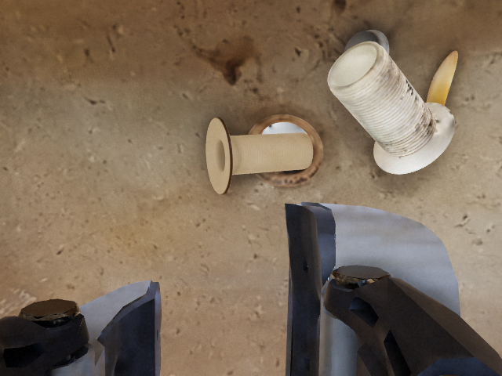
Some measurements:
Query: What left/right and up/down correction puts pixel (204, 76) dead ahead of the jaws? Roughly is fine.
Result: left 0.03 metres and up 0.09 metres
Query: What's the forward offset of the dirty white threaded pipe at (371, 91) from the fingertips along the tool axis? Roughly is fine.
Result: 0.18 metres
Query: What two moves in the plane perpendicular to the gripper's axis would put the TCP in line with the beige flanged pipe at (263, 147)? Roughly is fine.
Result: right 0.02 metres and up 0.03 metres
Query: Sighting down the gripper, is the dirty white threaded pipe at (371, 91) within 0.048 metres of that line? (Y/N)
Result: N
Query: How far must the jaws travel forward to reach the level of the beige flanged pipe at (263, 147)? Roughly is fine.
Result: 0.26 metres
